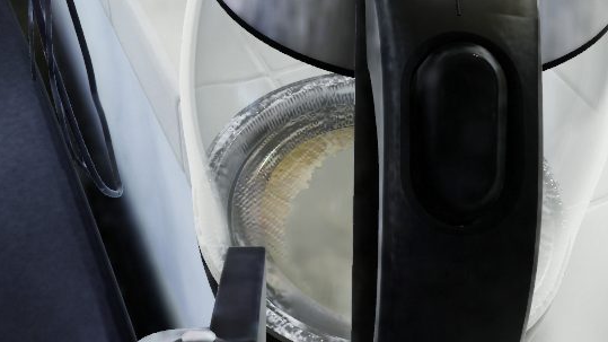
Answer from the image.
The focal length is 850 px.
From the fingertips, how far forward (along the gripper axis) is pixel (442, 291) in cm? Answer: Pixel (442, 291): 1.0 centimeters.
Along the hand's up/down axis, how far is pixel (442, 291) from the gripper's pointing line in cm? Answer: 0.8 centimeters down in the tool frame.
